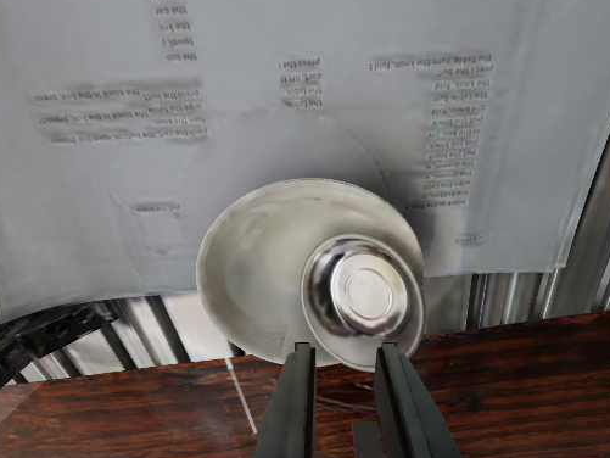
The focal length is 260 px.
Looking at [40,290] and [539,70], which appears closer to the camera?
[539,70]

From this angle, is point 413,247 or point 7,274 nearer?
point 413,247

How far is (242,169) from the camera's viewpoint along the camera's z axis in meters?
0.128

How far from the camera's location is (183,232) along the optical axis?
143 mm

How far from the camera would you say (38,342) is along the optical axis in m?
0.148

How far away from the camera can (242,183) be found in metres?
0.131

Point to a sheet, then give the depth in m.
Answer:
(594, 165), 0.115 m

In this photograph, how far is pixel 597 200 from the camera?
4.88 inches

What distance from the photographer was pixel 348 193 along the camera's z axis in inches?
3.88

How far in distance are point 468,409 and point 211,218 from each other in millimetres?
239

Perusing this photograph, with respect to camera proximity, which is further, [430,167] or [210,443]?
[210,443]

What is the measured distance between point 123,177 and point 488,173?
0.179 metres

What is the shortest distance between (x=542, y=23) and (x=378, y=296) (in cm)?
13.2

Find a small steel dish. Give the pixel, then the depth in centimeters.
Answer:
(364, 314), 12.8 centimeters

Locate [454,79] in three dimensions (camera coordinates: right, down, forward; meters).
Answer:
(0.065, -0.064, 0.107)

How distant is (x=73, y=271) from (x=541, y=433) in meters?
0.365

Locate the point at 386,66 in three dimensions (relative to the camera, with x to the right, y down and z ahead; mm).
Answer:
(35, -68, 107)

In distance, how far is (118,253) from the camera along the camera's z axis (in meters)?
0.149

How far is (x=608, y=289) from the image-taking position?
14.7 centimetres
